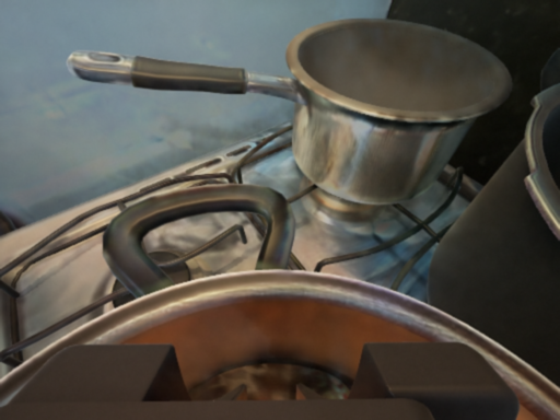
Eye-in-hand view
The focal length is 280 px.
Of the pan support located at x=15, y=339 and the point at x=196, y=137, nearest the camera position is the pan support located at x=15, y=339.
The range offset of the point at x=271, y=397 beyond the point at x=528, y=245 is 5.2 cm.
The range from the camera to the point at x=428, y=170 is 23.8 cm.
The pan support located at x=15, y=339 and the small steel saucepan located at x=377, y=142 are 32.4 cm apart.
